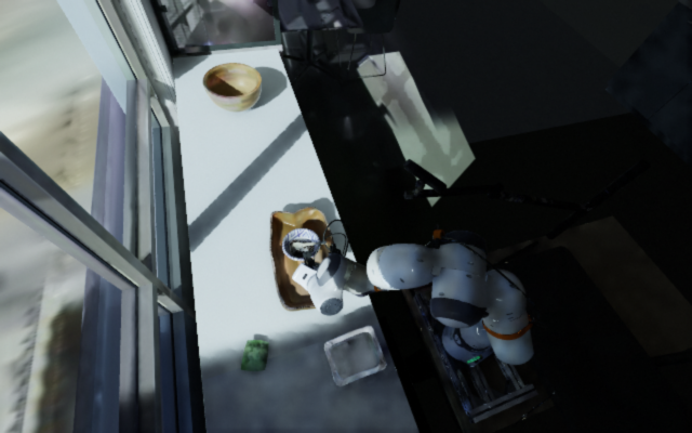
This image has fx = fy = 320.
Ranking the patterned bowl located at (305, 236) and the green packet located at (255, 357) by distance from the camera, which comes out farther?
the patterned bowl
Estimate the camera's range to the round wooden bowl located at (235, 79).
1831 mm
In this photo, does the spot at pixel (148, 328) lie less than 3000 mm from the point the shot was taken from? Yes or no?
yes
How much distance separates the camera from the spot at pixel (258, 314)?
1223 mm
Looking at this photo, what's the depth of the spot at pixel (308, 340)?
1190 mm
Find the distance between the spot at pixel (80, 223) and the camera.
824 mm
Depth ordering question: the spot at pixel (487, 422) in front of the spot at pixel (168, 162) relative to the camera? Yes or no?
yes
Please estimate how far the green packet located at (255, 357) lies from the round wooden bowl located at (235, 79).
1484 mm
